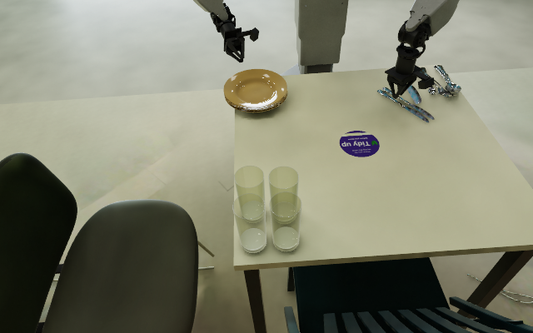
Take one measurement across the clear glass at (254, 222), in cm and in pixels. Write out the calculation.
Physical size ≈ 6.4 cm
Edges: (236, 224), (265, 222)
Size in pixels = √((265 − 236)² + (224 − 222)²) = 29 px
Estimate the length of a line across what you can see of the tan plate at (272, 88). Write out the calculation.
Physical size ≈ 22.5 cm
Edges: (223, 88), (287, 88)
Size in pixels = 287 − 223 = 64 px
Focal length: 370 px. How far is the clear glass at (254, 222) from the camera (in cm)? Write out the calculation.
Depth = focal length × physical size / size in pixels = 370 × 6.4 / 29 = 81.7 cm
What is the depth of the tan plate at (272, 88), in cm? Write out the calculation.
Depth = focal length × physical size / size in pixels = 370 × 22.5 / 64 = 130.1 cm
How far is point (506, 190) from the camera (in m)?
0.975
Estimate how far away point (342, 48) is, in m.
2.984
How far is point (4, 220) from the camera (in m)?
1.005
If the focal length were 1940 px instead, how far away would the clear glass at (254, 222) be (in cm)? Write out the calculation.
Depth = focal length × physical size / size in pixels = 1940 × 6.4 / 29 = 428.1 cm
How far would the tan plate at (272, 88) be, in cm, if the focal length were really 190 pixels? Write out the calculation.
Depth = focal length × physical size / size in pixels = 190 × 22.5 / 64 = 66.8 cm
